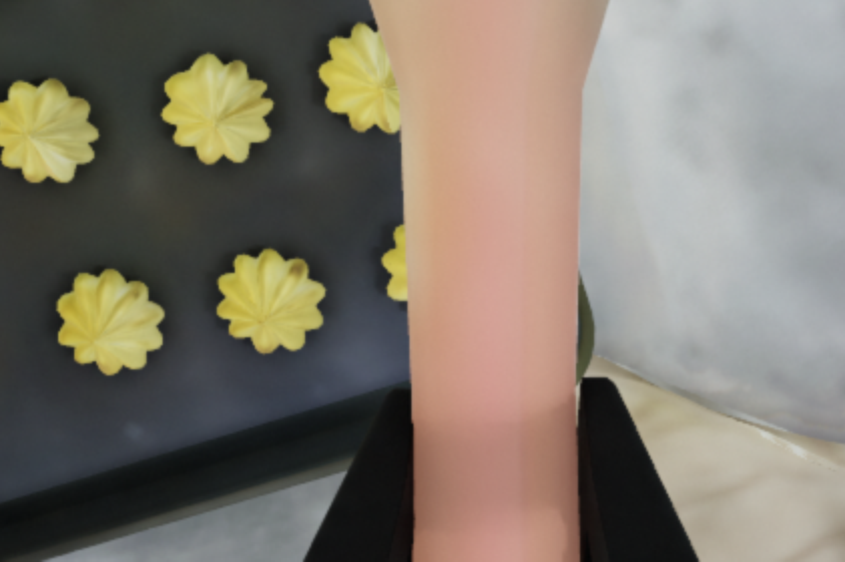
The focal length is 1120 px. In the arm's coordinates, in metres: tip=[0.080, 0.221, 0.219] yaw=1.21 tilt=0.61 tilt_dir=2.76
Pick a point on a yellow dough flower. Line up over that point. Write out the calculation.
Yellow dough flower: pixel (275, 292)
Going straight down, the gripper lands at: (491, 154)
Gap right in the picture ≈ -0.068 m
Gap up in the picture ≈ -0.042 m
Picture right, in the arm's axes = (cos(yaw), sin(yaw)) = (cos(1.21), sin(1.21)) = (0.353, 0.936)
Picture up, in the arm's axes = (-sin(yaw), cos(yaw)) = (-0.936, 0.353)
Move = gap right × picture right + gap up × picture up = -0.068 × (0.353, 0.936) + (-0.042) × (-0.936, 0.353) = (0.015, -0.078) m
Goal = tip + move = (0.080, 0.221) + (0.015, -0.078) = (0.095, 0.143) m
Distance to move = √(0.015² + (-0.078)²) = 0.079 m
Lined up to begin with (within 0.02 m)? 0.079 ≥ 0.02, so no
